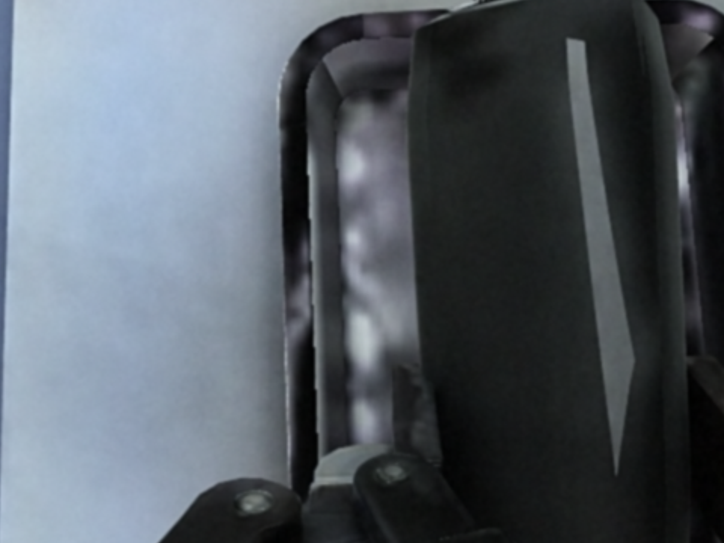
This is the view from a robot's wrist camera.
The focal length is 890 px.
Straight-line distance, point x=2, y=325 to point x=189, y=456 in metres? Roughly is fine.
approximately 0.06 m
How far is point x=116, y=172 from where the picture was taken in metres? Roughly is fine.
approximately 0.25 m
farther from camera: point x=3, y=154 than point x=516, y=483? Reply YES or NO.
YES
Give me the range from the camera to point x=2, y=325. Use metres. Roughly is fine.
approximately 0.25 m
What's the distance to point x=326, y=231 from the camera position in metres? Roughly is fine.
approximately 0.23 m
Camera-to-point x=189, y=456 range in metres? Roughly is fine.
approximately 0.24 m
